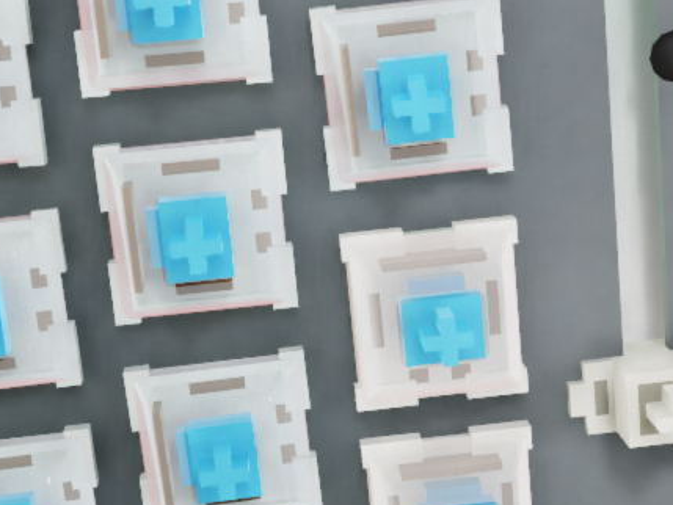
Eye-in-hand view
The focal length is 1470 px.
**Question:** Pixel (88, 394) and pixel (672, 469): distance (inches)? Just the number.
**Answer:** 2

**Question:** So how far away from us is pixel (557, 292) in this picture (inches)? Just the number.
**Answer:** 5

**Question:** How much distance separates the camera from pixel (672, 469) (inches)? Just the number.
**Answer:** 5

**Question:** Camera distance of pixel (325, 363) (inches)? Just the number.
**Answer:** 5

